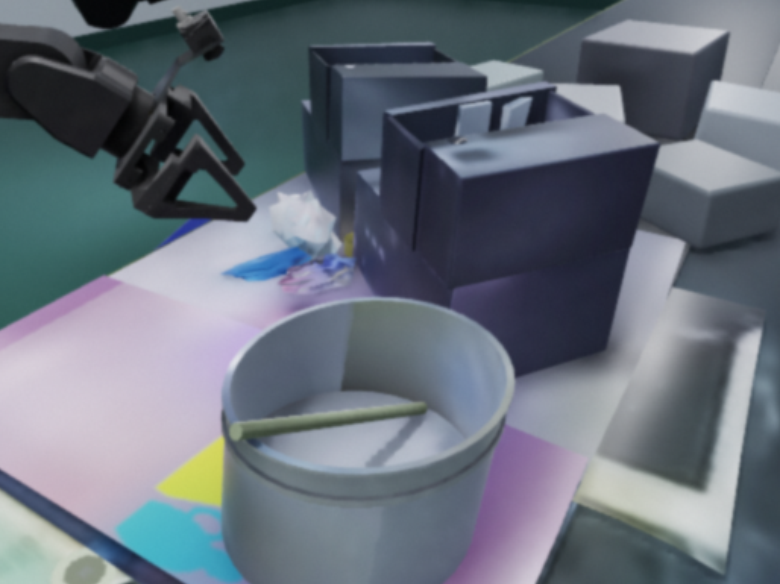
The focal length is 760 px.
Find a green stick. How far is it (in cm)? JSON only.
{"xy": [270, 425], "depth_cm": 30.4}
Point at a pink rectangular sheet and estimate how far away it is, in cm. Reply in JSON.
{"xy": [102, 437], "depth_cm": 43.6}
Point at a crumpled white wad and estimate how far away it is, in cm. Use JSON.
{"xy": [296, 214], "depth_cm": 64.7}
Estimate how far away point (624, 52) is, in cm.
93.4
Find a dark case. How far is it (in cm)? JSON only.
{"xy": [536, 241], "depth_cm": 44.2}
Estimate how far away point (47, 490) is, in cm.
39.8
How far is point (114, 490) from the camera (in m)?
0.40
